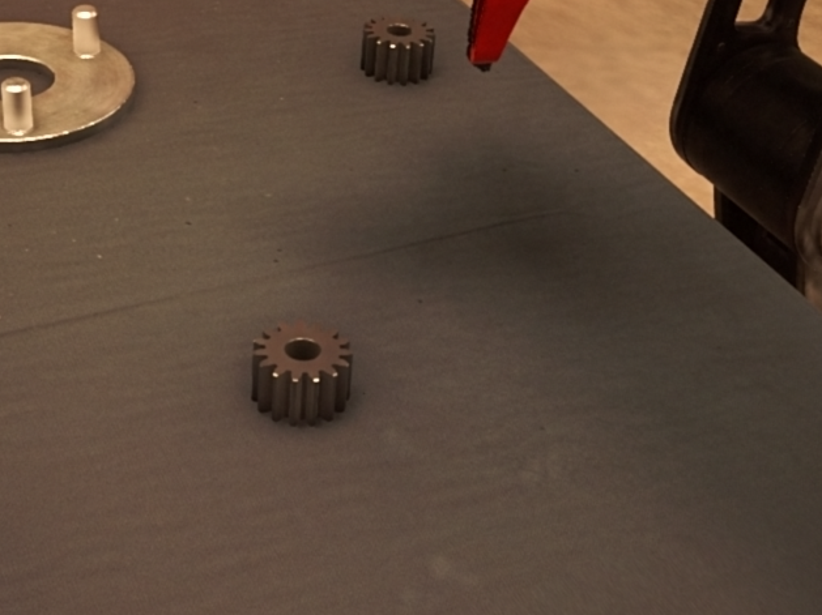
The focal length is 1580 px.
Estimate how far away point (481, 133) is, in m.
0.875
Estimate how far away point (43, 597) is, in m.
0.574
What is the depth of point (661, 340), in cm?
73.2
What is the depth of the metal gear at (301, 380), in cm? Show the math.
Actual size: about 4.5 cm
Endpoints: (299, 422), (304, 321)
Size in pixels = sqrt((304 - 299)^2 + (422 - 321)^2) = 101 px
Distance from the camera = focal length * actual size / size in pixels = 1580 * 4.5 / 101 = 70.4 cm
